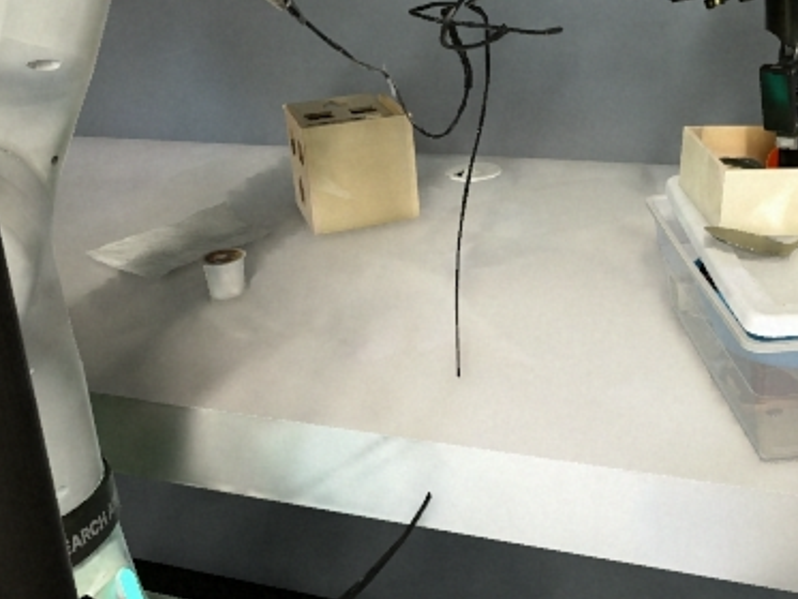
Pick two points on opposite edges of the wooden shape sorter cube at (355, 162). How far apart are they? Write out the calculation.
True size: about 16.8 cm
Endpoints: (293, 171), (414, 155)
Apparent size = sqrt((414 - 293)^2 + (171 - 155)^2) = 122 px
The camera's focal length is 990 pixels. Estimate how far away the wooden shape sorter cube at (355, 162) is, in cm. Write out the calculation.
Distance = focal length * true size / apparent size = 990 * 16.8 / 122 = 136.3 cm
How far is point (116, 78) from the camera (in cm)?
172.6
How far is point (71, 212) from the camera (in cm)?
139.6
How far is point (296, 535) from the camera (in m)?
1.974
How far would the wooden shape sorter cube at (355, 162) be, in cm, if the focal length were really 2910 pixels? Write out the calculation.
Distance = focal length * true size / apparent size = 2910 * 16.8 / 122 = 400.7 cm
